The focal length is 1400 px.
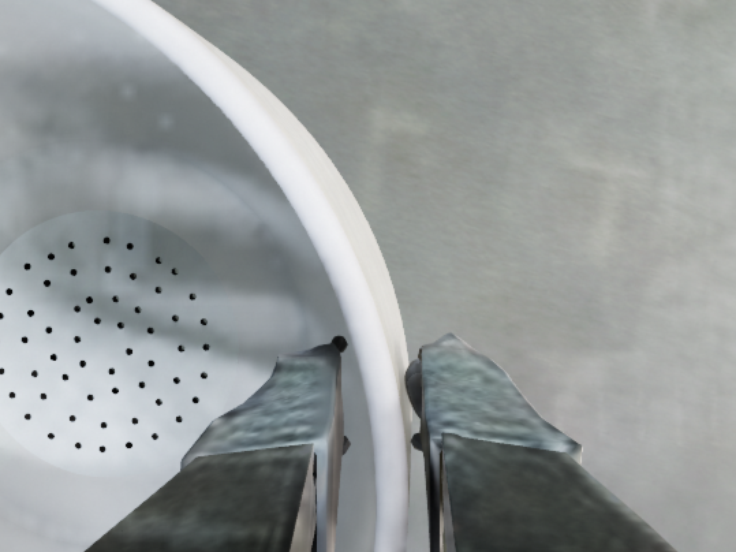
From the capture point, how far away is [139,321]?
0.250 meters

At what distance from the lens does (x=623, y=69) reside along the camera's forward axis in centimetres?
29.1

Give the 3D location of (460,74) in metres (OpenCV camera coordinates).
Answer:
(0.019, -0.041, 0.288)

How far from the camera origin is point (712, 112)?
29.4cm

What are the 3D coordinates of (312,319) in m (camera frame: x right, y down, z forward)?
(-0.010, 0.007, 0.243)

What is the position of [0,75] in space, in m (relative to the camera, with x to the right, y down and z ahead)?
(-0.059, -0.032, 0.227)

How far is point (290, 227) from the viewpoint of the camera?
0.237 meters

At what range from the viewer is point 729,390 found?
0.300 metres

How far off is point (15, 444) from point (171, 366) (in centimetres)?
3.2

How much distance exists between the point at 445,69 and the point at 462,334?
5.5 centimetres

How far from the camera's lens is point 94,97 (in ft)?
0.769

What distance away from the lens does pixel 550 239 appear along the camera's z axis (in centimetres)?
29.3

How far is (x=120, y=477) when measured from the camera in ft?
0.831

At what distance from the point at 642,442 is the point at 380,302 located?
16.4 cm

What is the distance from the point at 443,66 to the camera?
288 mm

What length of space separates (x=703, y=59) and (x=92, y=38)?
140mm

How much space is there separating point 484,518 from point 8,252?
15.8 centimetres
